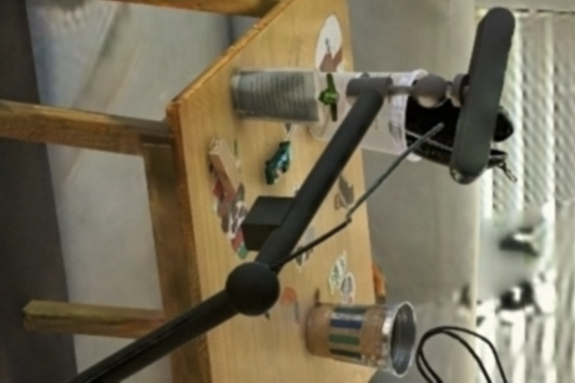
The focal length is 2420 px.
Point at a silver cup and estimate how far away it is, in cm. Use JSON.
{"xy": [354, 324], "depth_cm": 308.1}
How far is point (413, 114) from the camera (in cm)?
304.1
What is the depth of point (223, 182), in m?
2.84
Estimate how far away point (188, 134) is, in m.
2.75
